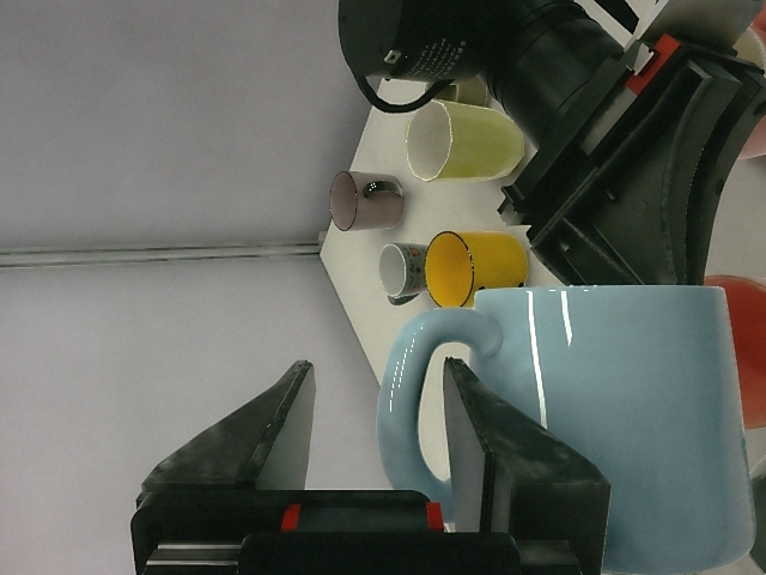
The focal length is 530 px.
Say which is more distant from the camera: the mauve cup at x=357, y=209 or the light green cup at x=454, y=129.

The mauve cup.

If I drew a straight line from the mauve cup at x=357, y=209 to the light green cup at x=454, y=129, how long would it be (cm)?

26.2 cm.

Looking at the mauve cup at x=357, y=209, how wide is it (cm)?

8.4 cm.

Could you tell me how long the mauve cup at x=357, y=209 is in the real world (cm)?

12.0 cm.

